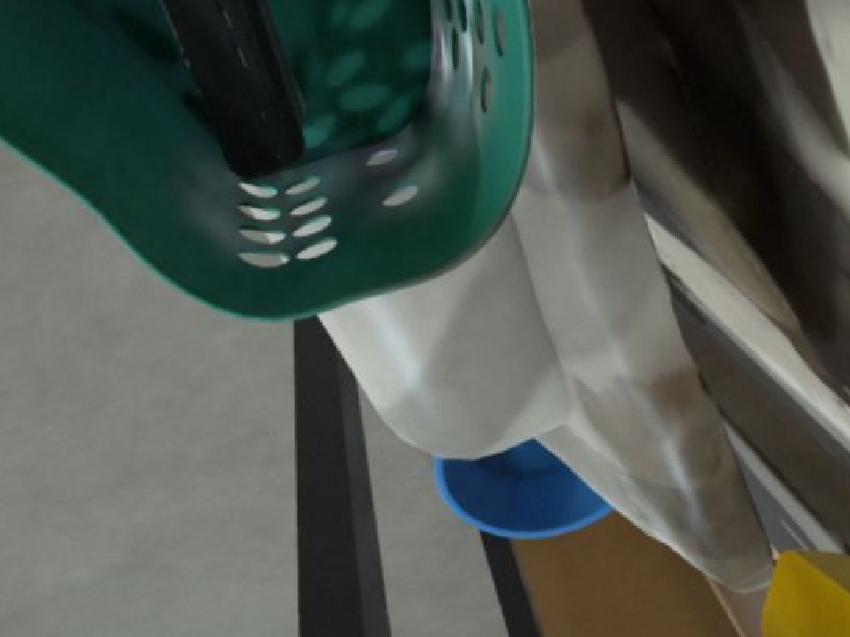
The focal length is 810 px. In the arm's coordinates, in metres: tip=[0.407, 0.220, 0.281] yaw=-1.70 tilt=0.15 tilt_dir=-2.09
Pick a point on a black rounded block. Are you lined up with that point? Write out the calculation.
Black rounded block: at (221, 36)
Spot straight below the gripper: (307, 54)
Offset right in the picture ≈ -0.028 m
Offset up in the picture ≈ 0.020 m
Picture right, in the arm's axes = (cos(yaw), sin(yaw)) = (cos(-1.70), sin(-1.70)) = (-0.129, -0.992)
Picture up, in the arm's axes = (-sin(yaw), cos(yaw)) = (0.992, -0.129)
Move = offset right × picture right + offset up × picture up = -0.028 × (-0.129, -0.992) + 0.020 × (0.992, -0.129) = (0.023, 0.025) m
Target = tip + move = (0.407, 0.220) + (0.023, 0.025) = (0.430, 0.245) m
Length of the move = √(0.023² + 0.025²) = 0.034 m
Lined up (within 0.02 m)? 0.034 ≥ 0.02, so no
